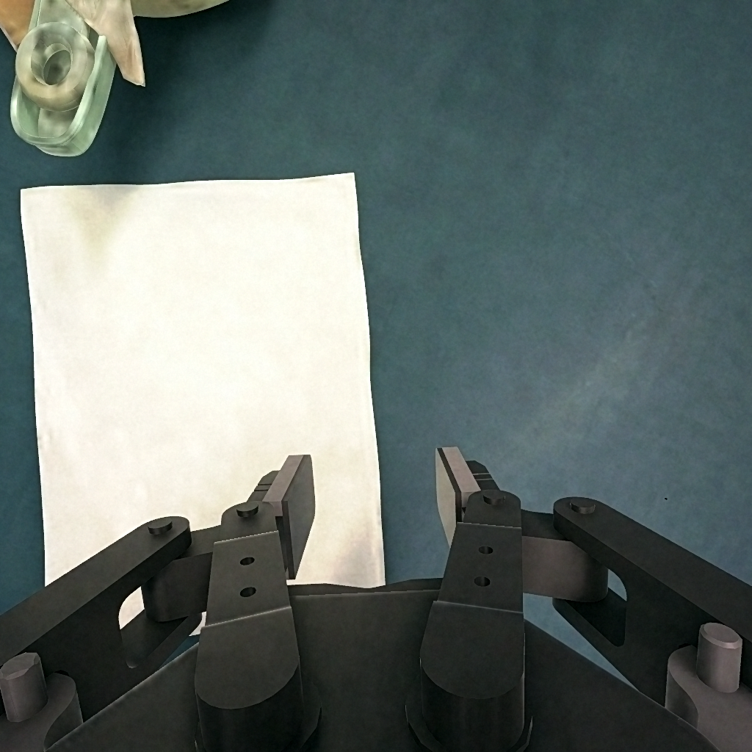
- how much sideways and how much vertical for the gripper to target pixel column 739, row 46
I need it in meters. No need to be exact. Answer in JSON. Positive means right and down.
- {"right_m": 0.18, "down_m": -0.18}
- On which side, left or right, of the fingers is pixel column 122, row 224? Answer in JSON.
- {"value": "left"}
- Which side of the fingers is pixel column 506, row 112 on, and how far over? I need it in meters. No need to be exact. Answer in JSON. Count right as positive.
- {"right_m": 0.06}
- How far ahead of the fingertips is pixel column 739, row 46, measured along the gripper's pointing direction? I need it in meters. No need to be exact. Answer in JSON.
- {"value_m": 0.12}
